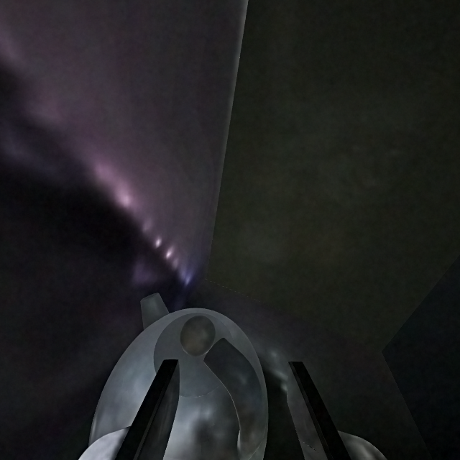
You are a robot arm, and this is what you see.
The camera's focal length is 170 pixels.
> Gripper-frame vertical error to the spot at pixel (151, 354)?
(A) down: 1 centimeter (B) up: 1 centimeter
(A)
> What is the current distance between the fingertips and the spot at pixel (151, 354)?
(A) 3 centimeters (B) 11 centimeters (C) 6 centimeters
(C)
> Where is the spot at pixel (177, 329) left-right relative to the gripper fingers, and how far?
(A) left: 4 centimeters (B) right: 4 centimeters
(A)
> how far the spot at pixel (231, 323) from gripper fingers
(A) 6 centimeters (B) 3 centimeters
(A)
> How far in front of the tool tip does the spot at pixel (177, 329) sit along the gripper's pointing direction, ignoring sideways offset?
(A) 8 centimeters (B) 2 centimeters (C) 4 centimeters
(C)
